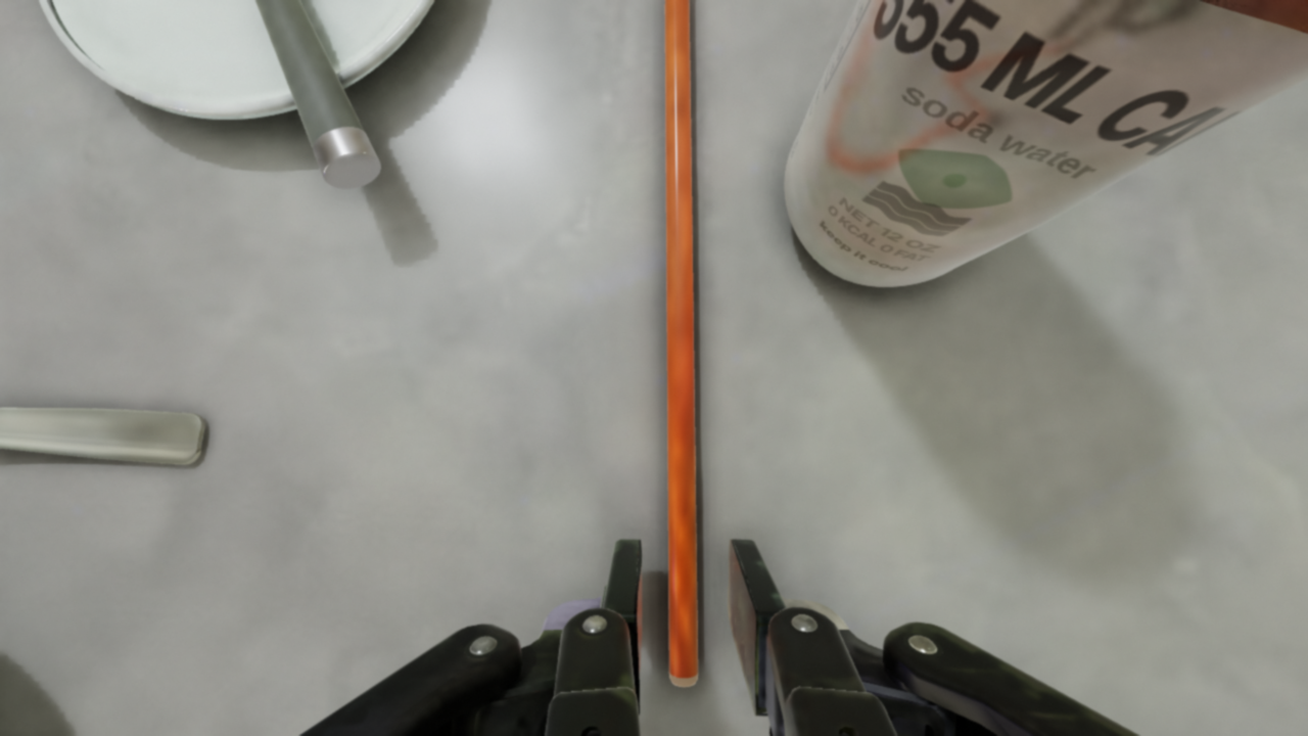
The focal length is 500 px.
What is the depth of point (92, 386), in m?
0.159
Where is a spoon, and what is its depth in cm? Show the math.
Location: (320, 118)
Opposite edges: (294, 100), (339, 78)
Apparent span = √((339 - 294)² + (100 - 78)²) = 50 px
Actual span ≈ 1.4 cm
Distance from the camera = focal length · actual span / apparent span = 500 · 1.4 / 50 = 14.0 cm
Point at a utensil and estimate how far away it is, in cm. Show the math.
Location: (62, 432)
Opposite edges: (99, 458), (103, 409)
Apparent span = √((103 - 99)² + (458 - 409)²) = 49 px
Actual span ≈ 1.5 cm
Distance from the camera = focal length · actual span / apparent span = 500 · 1.5 / 49 = 15.3 cm
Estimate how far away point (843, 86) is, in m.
0.104
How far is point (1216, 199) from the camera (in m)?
0.163
